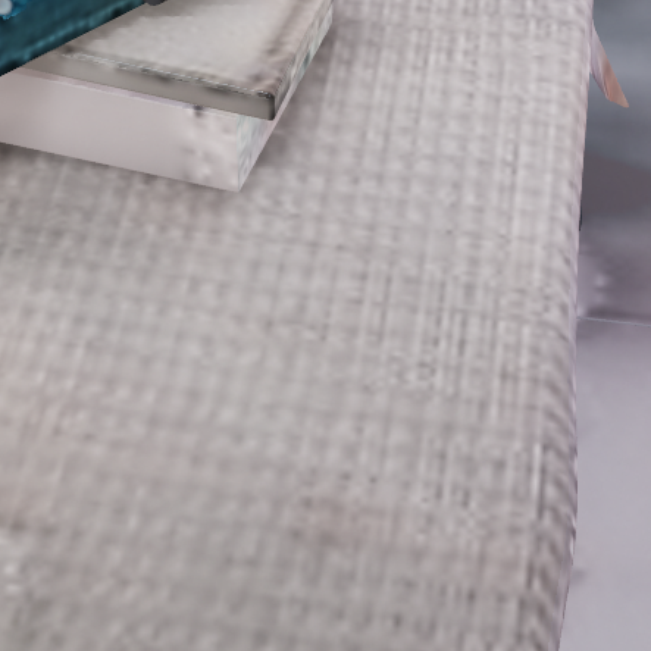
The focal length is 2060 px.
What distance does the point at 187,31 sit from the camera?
63.2 cm

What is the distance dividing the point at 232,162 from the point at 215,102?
2.2cm

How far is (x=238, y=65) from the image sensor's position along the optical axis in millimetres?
619

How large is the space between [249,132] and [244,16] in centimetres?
3.7

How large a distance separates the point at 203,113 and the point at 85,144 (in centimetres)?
4.6

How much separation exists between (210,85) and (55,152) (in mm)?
65

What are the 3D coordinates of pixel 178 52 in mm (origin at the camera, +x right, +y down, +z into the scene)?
(-45, -83, 624)

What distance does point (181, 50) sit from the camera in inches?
24.59

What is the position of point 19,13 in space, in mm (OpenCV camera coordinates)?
(-89, -91, 599)

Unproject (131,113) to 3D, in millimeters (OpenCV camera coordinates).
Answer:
(-59, -65, 629)

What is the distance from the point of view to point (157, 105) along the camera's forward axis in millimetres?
623

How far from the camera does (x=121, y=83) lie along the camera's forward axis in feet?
2.046

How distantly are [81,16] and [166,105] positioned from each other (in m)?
0.037

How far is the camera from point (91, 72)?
62.5 centimetres

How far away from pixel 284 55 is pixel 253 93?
0.020 meters

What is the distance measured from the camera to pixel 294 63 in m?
0.625

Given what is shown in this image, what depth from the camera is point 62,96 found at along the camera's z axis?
633 millimetres

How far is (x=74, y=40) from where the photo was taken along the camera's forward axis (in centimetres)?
62.8
